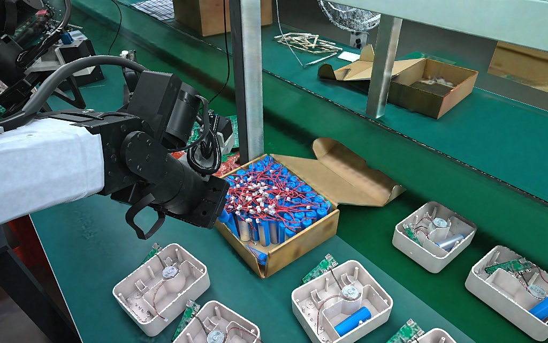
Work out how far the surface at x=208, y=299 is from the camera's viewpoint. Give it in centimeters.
59.3
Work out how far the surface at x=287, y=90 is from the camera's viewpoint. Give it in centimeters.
120.6
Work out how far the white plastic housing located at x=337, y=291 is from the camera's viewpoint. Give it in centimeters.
58.1
